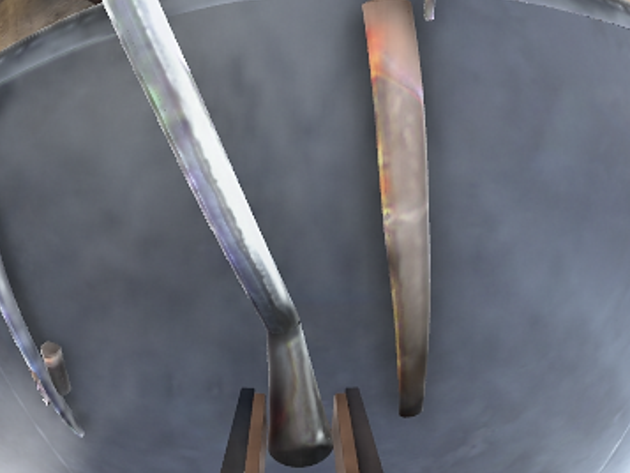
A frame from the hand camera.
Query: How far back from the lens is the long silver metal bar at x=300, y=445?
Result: About 0.085m
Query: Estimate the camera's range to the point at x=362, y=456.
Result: About 0.071m
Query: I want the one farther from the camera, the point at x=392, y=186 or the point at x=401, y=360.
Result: The point at x=401, y=360
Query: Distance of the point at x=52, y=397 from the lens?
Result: About 0.127m
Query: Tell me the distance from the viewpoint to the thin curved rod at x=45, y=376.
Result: About 0.124m
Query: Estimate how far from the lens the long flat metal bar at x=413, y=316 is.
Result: About 0.120m
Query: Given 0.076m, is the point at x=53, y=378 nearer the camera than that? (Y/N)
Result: N
